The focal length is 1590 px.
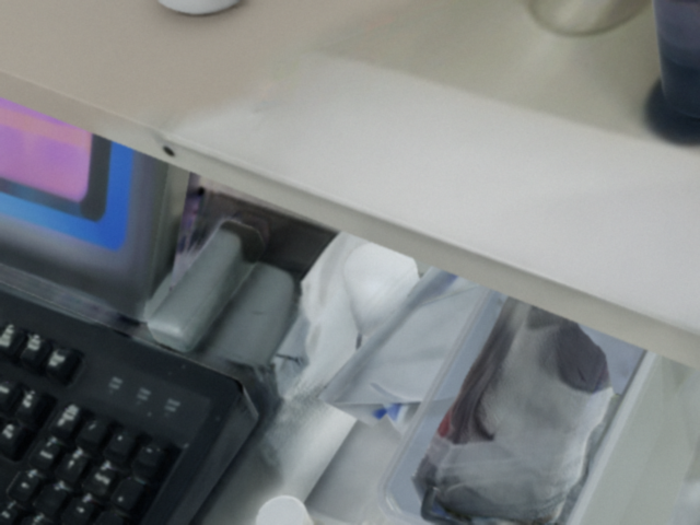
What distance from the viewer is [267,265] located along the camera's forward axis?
0.901 metres

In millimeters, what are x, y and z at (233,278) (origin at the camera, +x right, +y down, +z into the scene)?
(-65, 9, 881)

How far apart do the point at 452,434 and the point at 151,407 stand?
0.156 meters

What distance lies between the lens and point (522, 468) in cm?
81.1

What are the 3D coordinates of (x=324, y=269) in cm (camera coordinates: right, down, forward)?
(-1.4, 0.4, 88.9)

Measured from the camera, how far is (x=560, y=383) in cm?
82.9

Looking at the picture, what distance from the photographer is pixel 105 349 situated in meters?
0.847

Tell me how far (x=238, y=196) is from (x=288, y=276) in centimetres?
7.3

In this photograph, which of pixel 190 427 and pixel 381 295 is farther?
pixel 381 295

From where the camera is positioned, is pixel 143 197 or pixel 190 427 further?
pixel 143 197

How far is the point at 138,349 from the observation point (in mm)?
841

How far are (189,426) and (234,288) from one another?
0.106 meters

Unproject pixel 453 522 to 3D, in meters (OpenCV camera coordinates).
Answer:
(0.050, 0.126, 0.768)

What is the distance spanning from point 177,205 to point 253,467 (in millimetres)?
147

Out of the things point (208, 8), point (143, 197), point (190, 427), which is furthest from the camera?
point (143, 197)

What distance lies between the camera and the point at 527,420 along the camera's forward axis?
0.815 m

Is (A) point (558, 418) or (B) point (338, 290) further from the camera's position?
(B) point (338, 290)

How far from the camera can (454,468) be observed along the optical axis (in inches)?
30.85

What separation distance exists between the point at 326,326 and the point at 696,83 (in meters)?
0.435

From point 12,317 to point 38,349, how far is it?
3.7cm

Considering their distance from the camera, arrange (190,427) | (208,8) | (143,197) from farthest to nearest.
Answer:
1. (143,197)
2. (190,427)
3. (208,8)

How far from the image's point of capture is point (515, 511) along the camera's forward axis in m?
0.805

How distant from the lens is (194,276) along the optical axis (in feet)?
2.880
